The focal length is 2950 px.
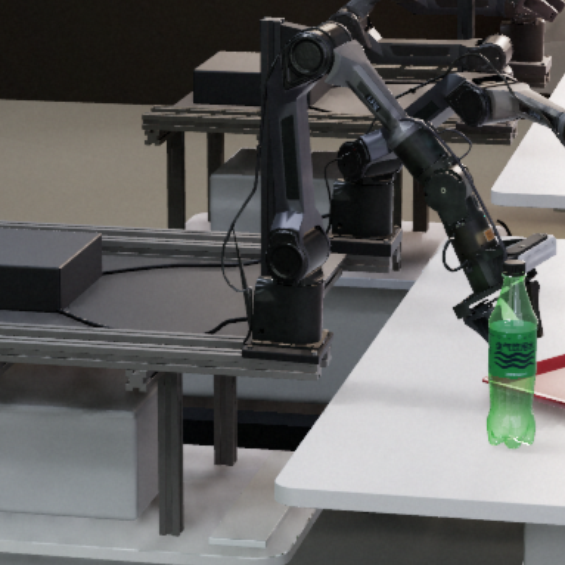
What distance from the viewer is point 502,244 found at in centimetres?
381.7

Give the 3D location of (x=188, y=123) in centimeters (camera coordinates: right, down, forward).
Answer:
(-18.1, -30.6, 566.7)

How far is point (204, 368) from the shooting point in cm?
403.2

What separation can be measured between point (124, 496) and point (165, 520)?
8.7 cm

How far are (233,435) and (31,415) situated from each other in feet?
1.304

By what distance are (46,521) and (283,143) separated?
75.3cm

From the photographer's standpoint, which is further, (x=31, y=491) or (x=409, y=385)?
(x=31, y=491)

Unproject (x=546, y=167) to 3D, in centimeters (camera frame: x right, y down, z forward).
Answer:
(48.8, -21.3, 544.3)

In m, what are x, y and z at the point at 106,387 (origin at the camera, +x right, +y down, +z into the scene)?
(-0.263, 0.157, 4.429)

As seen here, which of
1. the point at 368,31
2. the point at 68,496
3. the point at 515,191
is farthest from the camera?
the point at 368,31

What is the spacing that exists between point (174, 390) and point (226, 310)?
0.173m

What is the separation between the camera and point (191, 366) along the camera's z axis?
403.6cm

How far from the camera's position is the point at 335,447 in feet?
12.488

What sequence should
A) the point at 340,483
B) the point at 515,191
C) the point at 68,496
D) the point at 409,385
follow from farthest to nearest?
the point at 515,191 → the point at 68,496 → the point at 409,385 → the point at 340,483

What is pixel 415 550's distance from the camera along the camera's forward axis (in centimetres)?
565.8

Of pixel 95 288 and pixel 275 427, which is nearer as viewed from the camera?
pixel 95 288

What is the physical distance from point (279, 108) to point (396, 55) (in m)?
1.649

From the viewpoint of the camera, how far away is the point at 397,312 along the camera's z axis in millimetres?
4470

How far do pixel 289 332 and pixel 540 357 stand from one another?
16.55 inches

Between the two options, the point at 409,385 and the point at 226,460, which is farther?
the point at 226,460

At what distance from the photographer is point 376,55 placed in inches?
219.61

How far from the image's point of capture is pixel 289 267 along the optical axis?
3971mm

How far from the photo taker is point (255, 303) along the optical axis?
4012mm
